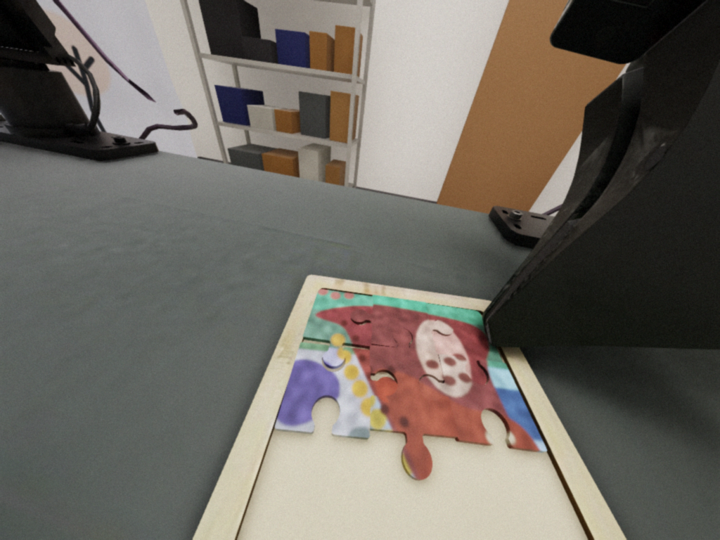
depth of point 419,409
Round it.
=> Relative to the camera, point 419,409 sits at a depth of 3 in.
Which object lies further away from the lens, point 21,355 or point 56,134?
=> Of the two, point 21,355 and point 56,134, the farther is point 56,134.
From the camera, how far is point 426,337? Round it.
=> The depth of point 426,337 is 4 in.
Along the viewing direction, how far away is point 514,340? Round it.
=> Seen from the camera, point 514,340 lies at a depth of 4 in.
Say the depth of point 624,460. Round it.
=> Point 624,460 lies at roughly 3 in from the camera.
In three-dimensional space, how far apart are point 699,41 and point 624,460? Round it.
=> A straight line from point 699,41 to point 624,460 would be 5 in long.
